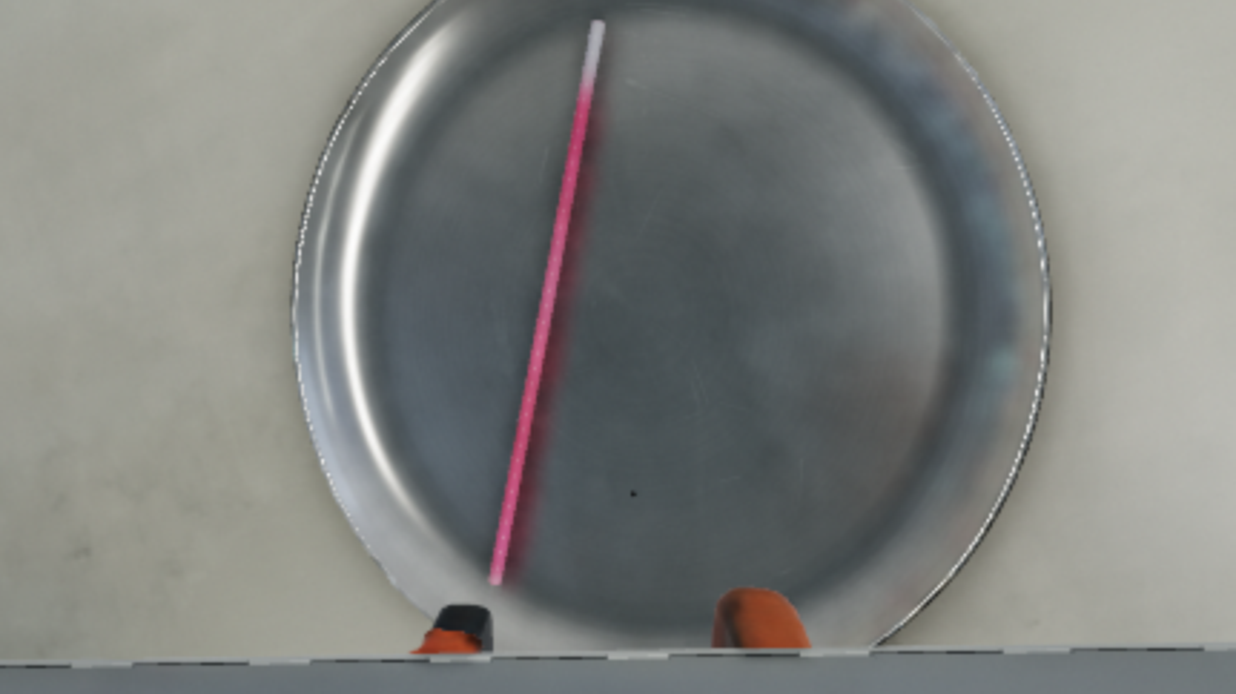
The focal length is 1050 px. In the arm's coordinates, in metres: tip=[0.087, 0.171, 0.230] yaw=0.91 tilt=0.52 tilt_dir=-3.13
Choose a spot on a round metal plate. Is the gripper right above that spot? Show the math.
Round metal plate: pixel (815, 328)
Where the gripper would land: (820, 455)
Error right in the image ≈ -0.002 m
Error up in the image ≈ 0.042 m
Image right, in the arm's axes = (cos(yaw), sin(yaw)) = (cos(0.91), sin(0.91)) = (0.614, 0.790)
Image up, in the arm's axes = (-sin(yaw), cos(yaw)) = (-0.790, 0.614)
Move = error right × image right + error up × image up = -0.002 × (0.614, 0.790) + 0.042 × (-0.790, 0.614) = (-0.034, 0.024) m
Goal = tip + move = (0.087, 0.171) + (-0.034, 0.024) = (0.053, 0.195) m
Length of the move = √((-0.034)² + 0.024²) = 0.042 m
Lined up (within 0.02 m)? 0.042 ≥ 0.02, so no
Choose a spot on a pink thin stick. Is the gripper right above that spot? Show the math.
Pink thin stick: pixel (557, 250)
Where the gripper would land: (820, 455)
Error right in the image ≈ -0.089 m
Error up in the image ≈ 0.067 m
Image right, in the arm's axes = (cos(yaw), sin(yaw)) = (cos(0.91), sin(0.91)) = (0.614, 0.790)
Image up, in the arm's axes = (-sin(yaw), cos(yaw)) = (-0.790, 0.614)
Move = error right × image right + error up × image up = -0.089 × (0.614, 0.790) + 0.067 × (-0.790, 0.614) = (-0.108, -0.029) m
Goal = tip + move = (0.087, 0.171) + (-0.108, -0.029) = (-0.021, 0.142) m
Length of the move = √((-0.108)² + (-0.029)²) = 0.112 m
Lined up (within 0.02 m)? 0.112 ≥ 0.02, so no
